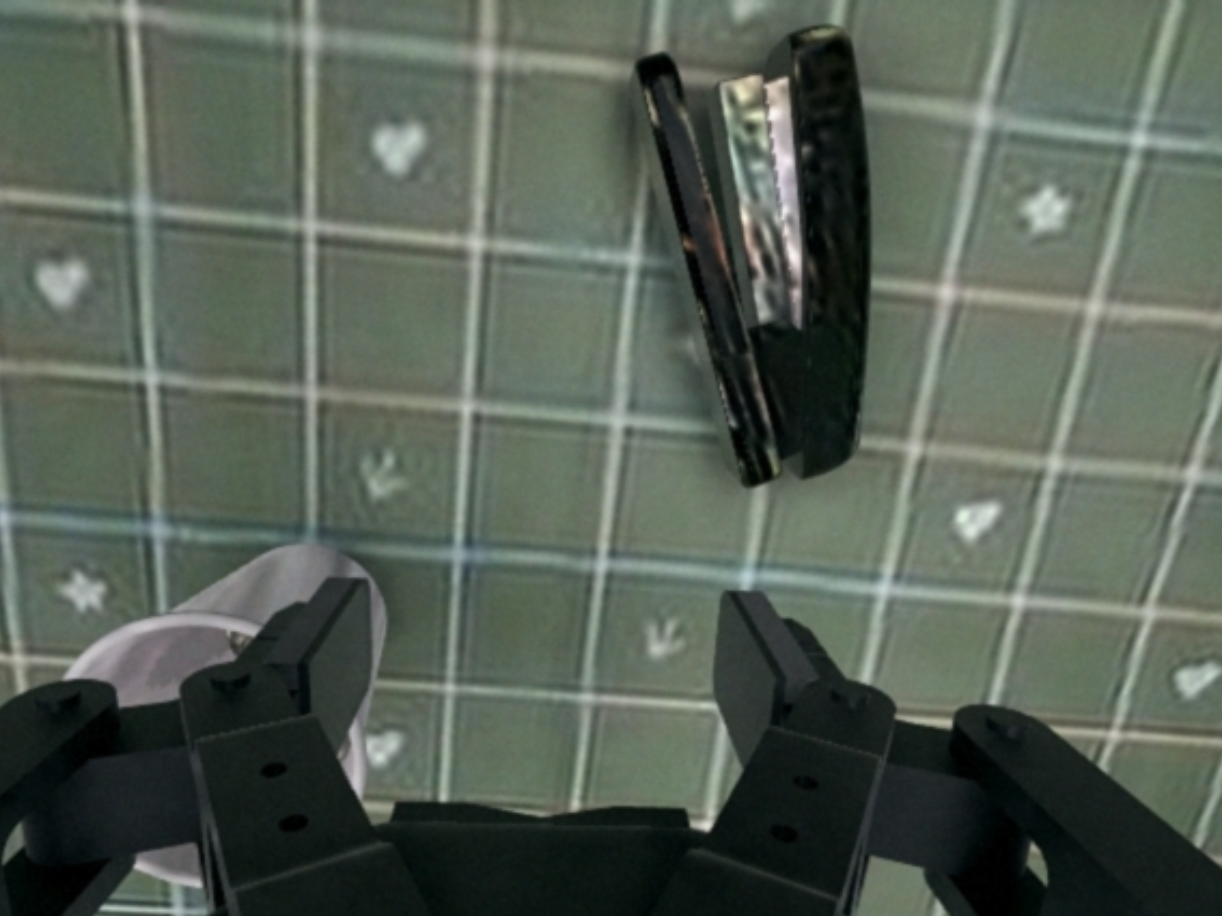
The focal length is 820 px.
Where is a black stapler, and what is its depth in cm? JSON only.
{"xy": [813, 270], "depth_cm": 22.1}
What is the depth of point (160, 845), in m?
0.103
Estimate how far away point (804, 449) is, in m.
0.236
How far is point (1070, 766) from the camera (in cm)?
9.6
